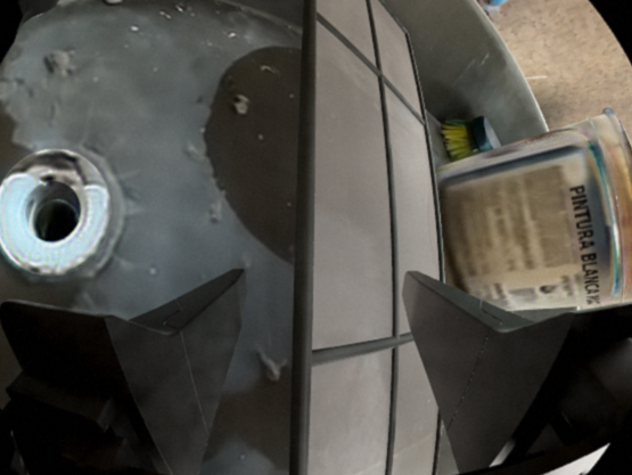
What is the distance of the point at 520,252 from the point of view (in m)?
0.22

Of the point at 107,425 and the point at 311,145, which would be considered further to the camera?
the point at 311,145

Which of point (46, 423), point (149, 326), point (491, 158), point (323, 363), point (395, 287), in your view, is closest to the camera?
point (46, 423)

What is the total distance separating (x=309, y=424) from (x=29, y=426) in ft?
0.26

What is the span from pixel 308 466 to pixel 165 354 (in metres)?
0.07

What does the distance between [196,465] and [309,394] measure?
0.04m

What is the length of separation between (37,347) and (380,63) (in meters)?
0.21

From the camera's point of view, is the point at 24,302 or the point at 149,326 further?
the point at 149,326

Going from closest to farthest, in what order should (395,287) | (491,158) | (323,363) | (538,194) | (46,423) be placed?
(46,423) < (323,363) < (395,287) < (538,194) < (491,158)

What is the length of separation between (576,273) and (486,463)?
0.21 metres

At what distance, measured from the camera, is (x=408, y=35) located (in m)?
0.24

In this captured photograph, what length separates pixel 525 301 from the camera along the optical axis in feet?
0.79

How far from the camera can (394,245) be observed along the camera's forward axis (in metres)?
0.15

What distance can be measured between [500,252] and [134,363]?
259 millimetres

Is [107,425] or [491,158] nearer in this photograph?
[107,425]

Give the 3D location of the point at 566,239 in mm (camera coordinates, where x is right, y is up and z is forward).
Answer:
(184, -1, 190)

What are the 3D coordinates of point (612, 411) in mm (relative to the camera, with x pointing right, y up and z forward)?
(46, -27, 30)

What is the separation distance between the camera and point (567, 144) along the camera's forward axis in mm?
196

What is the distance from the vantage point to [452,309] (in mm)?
79

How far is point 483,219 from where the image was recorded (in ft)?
0.79

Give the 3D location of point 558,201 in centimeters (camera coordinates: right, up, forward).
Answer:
(17.9, 2.7, 19.3)

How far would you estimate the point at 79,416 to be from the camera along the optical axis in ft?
0.12

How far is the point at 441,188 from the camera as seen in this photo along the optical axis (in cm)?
28.4
